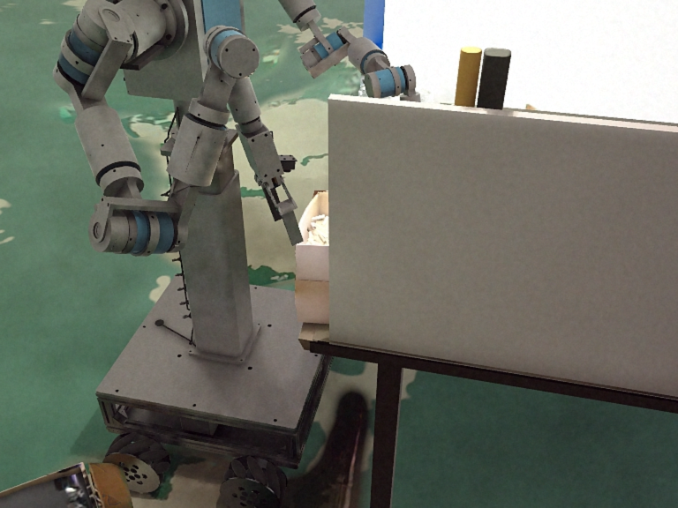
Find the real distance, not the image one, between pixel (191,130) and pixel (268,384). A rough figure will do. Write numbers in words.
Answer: three feet
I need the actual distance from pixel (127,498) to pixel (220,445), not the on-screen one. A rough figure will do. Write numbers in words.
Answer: one foot
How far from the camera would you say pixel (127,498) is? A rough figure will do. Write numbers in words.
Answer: six feet
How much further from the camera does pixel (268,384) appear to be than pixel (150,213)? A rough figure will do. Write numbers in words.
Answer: three feet
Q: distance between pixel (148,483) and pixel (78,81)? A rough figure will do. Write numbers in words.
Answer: four feet
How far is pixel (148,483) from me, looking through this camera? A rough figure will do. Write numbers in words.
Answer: six feet
